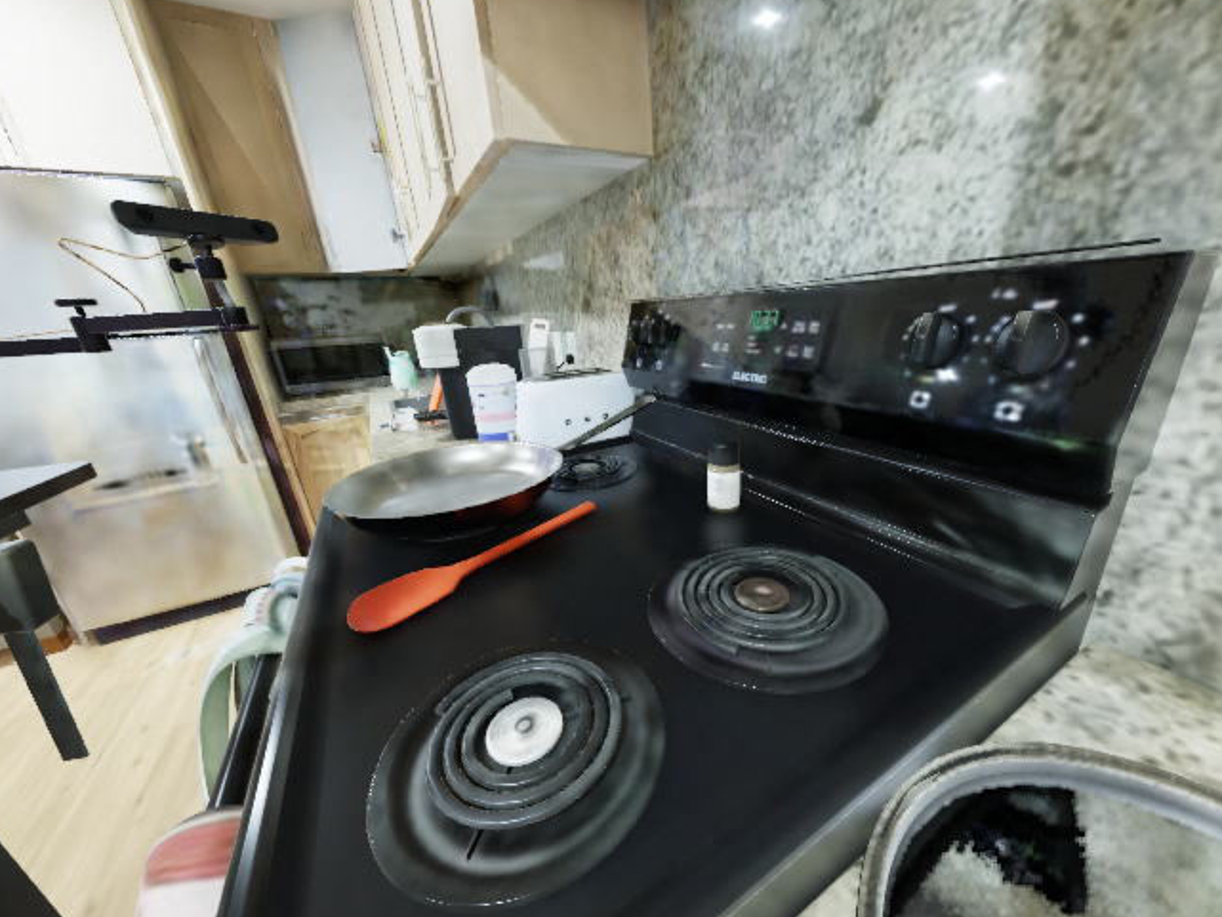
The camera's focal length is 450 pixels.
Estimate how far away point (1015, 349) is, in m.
0.34
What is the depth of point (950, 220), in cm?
45.5
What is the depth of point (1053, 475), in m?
0.36
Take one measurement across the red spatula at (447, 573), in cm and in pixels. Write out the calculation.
Actual size ≈ 30.3 cm
Edges: (349, 623), (590, 502)
Size in the image = √((590 - 349)² + (623 - 502)²) = 270 px
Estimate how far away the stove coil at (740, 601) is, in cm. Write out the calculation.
Actual size ≈ 15.2 cm
Edges: (674, 601), (849, 601)
Size in the image = 849 - 674 = 175 px
Distance from the camera = focal length × actual size / size in the image = 450 × 15.2 / 175 = 39.1 cm
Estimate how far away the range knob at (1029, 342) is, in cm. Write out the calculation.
Actual size ≈ 4.7 cm
Edges: (1008, 321), (1053, 365)
Size in the image = √((1053 - 1008)² + (365 - 321)²) = 63 px
Distance from the camera = focal length × actual size / size in the image = 450 × 4.7 / 63 = 33.6 cm
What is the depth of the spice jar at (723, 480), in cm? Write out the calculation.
Actual size ≈ 9.7 cm
Edges: (723, 438), (723, 512)
Size in the image = 512 - 438 = 74 px
Distance from the camera = focal length × actual size / size in the image = 450 × 9.7 / 74 = 59.0 cm
